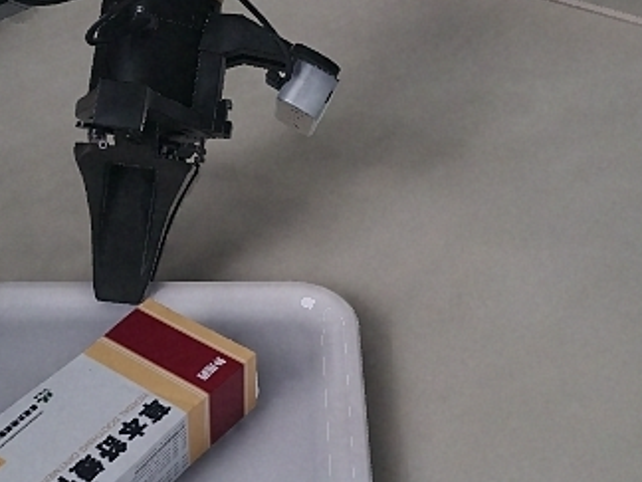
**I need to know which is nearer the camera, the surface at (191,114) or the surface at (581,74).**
The surface at (191,114).

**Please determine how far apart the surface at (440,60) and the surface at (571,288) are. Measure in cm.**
26.8 centimetres.

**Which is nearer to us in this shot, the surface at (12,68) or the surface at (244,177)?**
The surface at (244,177).

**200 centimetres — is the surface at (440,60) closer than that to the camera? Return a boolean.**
True

